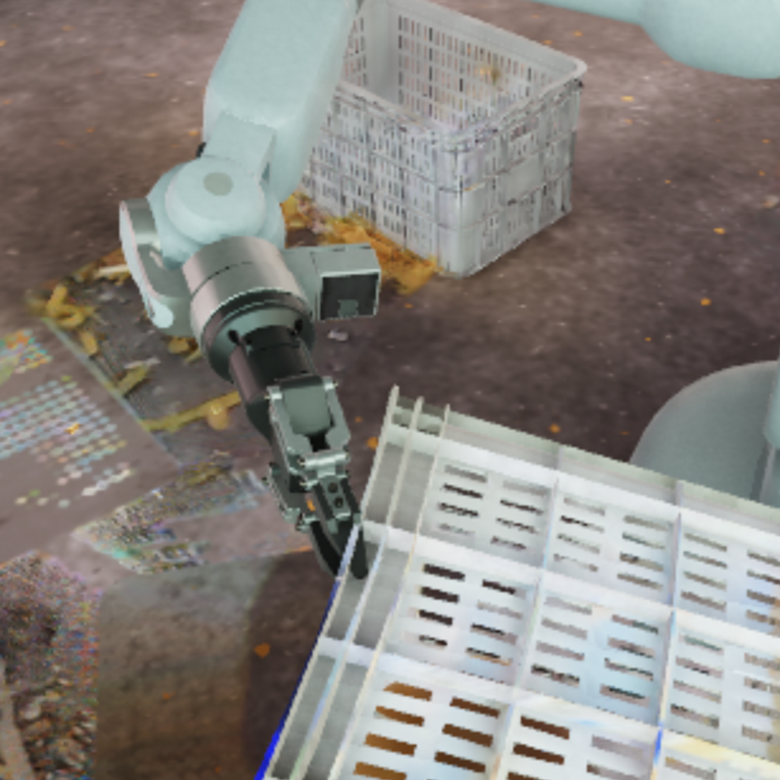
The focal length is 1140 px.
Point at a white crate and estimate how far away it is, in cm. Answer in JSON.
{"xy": [417, 174], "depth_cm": 191.6}
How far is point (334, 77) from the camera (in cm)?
84.9
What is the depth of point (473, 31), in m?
2.10
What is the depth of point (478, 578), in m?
0.62
